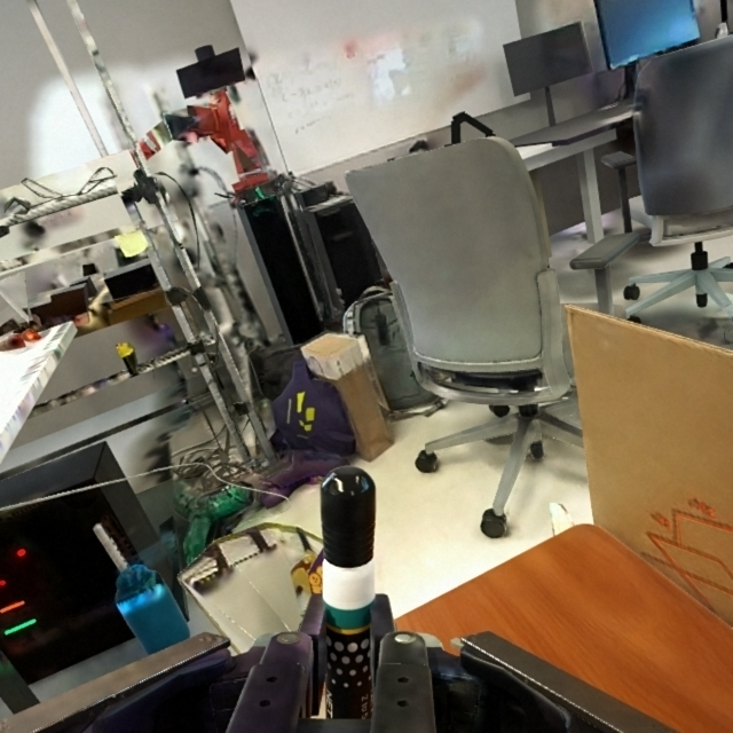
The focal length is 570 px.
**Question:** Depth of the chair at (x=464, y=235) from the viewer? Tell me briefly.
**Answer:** 1.25 meters or so.

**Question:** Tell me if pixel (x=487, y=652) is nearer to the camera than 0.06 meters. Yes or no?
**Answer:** no

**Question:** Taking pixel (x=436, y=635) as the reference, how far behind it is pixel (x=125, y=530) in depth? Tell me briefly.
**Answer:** Estimated 1.14 meters.

